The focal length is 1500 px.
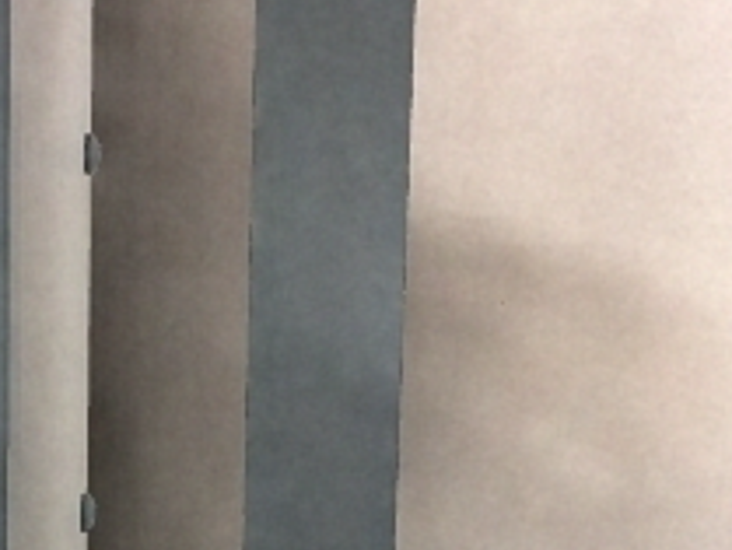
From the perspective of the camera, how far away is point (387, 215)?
0.141m

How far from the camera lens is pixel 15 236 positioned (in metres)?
0.142

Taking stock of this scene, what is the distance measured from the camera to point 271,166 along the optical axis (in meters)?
0.140

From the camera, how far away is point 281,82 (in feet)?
0.457

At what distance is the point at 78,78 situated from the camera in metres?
0.194

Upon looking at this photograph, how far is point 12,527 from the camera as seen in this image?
14.2 centimetres

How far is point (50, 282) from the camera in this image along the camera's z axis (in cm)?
16.9
